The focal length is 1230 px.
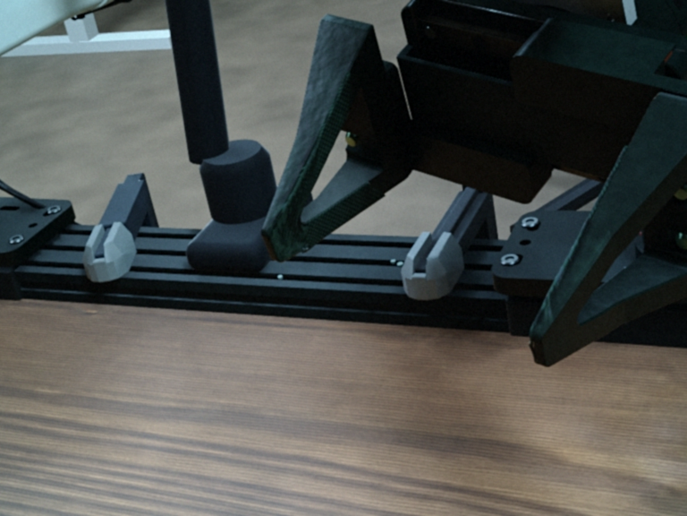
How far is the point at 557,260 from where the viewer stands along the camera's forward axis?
0.604 meters

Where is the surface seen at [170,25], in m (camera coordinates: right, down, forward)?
(-0.095, -0.127, 0.673)

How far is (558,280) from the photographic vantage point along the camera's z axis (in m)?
0.344

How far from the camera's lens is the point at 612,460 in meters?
0.524

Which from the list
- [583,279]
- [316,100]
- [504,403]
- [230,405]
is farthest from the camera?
[230,405]

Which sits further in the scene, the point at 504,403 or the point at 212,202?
the point at 212,202

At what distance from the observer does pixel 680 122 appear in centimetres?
34.6

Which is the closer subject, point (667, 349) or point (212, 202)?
point (667, 349)

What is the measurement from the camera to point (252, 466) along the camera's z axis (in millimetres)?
563

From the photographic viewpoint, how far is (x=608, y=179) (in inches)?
13.75

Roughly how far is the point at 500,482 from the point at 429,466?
34mm

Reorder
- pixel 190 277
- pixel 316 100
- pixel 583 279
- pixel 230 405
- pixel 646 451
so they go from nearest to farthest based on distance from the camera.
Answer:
pixel 583 279
pixel 316 100
pixel 646 451
pixel 230 405
pixel 190 277

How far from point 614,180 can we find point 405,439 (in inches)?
9.52

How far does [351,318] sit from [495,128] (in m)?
0.254

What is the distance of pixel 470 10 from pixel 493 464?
214 millimetres

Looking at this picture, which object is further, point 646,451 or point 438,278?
point 438,278

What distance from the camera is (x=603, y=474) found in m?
0.517

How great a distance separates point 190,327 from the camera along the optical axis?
685mm

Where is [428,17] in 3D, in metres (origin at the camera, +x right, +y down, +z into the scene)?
(0.029, -0.081, 0.418)

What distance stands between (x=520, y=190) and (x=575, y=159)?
0.089ft

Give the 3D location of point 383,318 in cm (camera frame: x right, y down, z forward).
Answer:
(2.1, 3.2, 65.0)

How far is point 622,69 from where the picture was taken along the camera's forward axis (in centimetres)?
36.5

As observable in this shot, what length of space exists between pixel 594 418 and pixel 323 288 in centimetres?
17.0
